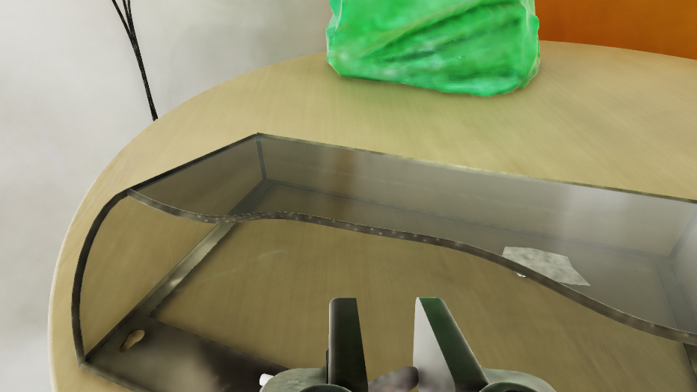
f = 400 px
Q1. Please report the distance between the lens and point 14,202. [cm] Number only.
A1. 60.0

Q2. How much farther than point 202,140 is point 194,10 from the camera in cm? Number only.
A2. 29.1

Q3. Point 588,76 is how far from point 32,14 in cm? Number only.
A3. 80.7

